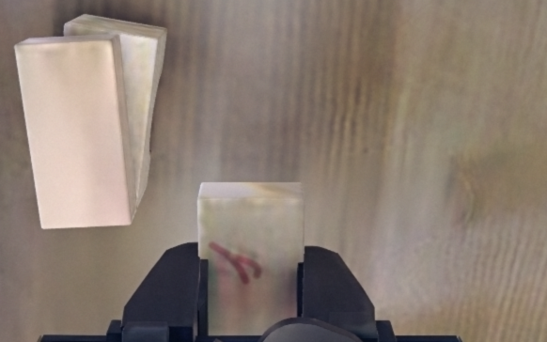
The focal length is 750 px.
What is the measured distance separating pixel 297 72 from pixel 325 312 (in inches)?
4.65

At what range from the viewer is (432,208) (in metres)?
0.289

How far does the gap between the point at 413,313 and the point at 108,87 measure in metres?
0.154

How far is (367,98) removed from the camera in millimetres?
275

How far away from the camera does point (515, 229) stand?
0.960 ft

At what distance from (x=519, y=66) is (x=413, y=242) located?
0.251 ft

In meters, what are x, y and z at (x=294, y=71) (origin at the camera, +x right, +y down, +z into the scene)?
(0.008, -0.036, 0.272)

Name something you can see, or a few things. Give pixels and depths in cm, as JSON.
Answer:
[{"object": "flat block", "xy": [66, 75], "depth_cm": 22.5}]

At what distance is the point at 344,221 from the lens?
29.0 cm

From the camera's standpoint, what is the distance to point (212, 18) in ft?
0.871

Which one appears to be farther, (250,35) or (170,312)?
(250,35)

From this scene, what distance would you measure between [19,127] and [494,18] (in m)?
0.175

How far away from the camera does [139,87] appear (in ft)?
0.794

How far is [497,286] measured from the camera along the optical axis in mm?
300

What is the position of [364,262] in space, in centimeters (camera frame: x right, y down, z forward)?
(3.5, 3.6, 29.5)

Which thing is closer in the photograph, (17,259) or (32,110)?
(32,110)

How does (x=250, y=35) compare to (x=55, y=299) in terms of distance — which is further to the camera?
(x=55, y=299)

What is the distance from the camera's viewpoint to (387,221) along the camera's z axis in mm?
290
